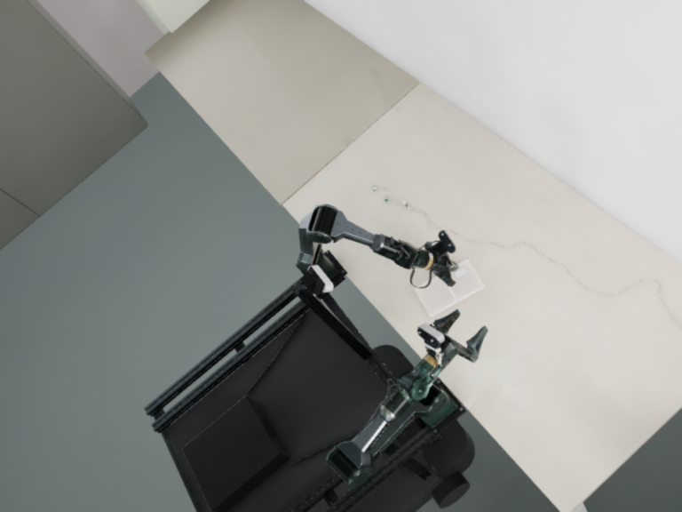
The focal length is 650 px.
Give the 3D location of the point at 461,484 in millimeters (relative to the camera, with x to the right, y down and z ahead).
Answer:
(429, 816, 2335)

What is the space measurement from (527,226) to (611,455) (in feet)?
2.324

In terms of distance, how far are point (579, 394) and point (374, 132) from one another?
1.197 metres

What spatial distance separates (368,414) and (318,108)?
4.144 feet

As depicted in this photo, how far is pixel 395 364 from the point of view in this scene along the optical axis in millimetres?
2571

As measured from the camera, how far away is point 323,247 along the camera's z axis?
7.458ft

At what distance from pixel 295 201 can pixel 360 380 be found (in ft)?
2.487

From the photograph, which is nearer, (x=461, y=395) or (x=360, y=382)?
(x=461, y=395)

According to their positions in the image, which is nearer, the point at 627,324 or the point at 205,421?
the point at 627,324

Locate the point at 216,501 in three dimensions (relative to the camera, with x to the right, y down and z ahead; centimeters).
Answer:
(-36.4, 71.6, 190.8)

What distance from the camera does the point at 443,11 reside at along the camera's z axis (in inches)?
72.81

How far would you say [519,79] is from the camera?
177.3 centimetres

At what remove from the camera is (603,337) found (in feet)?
5.800

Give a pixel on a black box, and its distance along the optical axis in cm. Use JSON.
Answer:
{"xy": [237, 460], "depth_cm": 194.5}

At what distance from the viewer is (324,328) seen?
6.977ft

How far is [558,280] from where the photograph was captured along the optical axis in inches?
74.48

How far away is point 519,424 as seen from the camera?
68.73 inches

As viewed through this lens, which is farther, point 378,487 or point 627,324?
point 378,487
